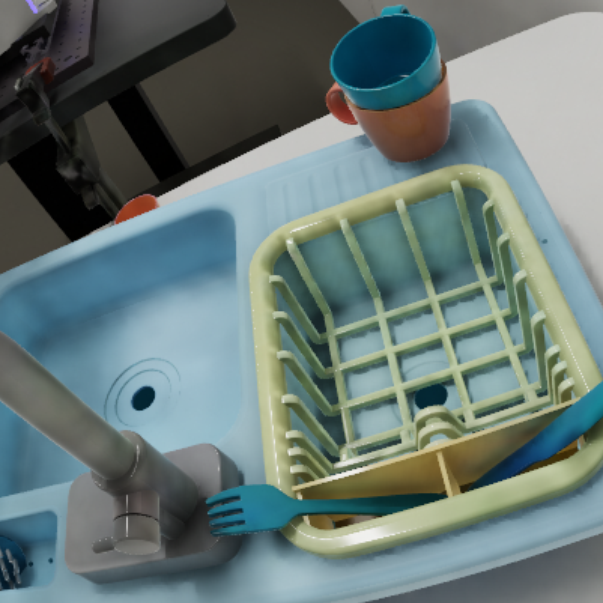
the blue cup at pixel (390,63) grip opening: 5.6 centimetres
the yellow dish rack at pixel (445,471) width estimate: 14.0 centimetres
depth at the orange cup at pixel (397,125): 33.5 centimetres
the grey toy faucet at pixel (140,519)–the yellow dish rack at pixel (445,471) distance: 11.4 centimetres
